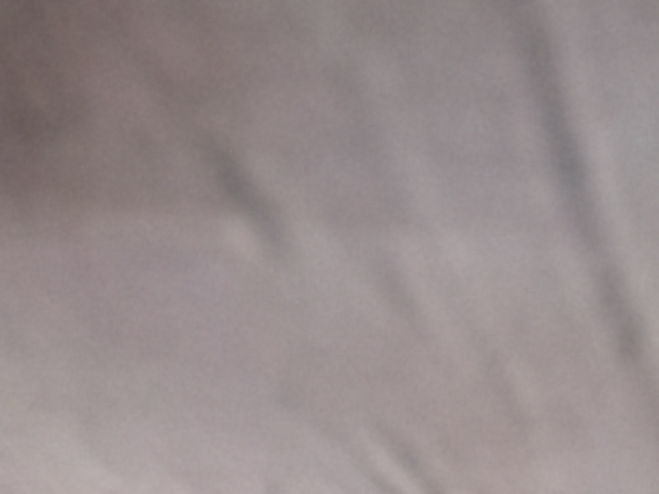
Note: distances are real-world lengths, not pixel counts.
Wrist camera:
Operator: dist the point at (279, 416) to the point at (503, 254)? Use a full sentence.
Robot: The point at (279, 416) and the point at (503, 254) sit about 2 centimetres from each other.
Operator: is the point at (256, 381) further away than 4 centimetres from cam
Return a boolean.
Robot: true
Operator: What is the true 3D distance from the point at (396, 410) to the point at (224, 317)? Use a full sentence.
Robot: The straight-line distance between the point at (396, 410) and the point at (224, 317) is 1 centimetre.
Operator: Please tell me the depth of the point at (503, 254) as seen from the camera. Use a full sentence.
Robot: The distance between the lens and the point at (503, 254) is 5 centimetres.
